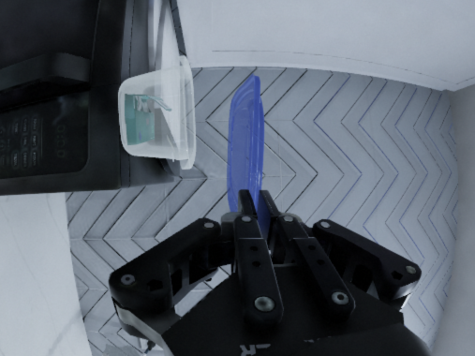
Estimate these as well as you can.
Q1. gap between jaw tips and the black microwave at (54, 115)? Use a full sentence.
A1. From the end effector fingertips to the black microwave at (54, 115) it is 21.9 centimeters.

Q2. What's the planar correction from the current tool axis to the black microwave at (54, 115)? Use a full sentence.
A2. It's 19.0 centimeters left and 5.4 centimeters up in the gripper's frame.

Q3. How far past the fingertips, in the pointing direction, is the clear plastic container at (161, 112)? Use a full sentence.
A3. Counting only the direction the gripper points, the clear plastic container at (161, 112) is ahead of the jaw tips by 7.3 centimeters.

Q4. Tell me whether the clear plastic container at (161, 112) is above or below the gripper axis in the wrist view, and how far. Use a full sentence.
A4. In the wrist view, the vertical jog that puts the tool tip in line with the clear plastic container at (161, 112) is 5.0 centimeters up.

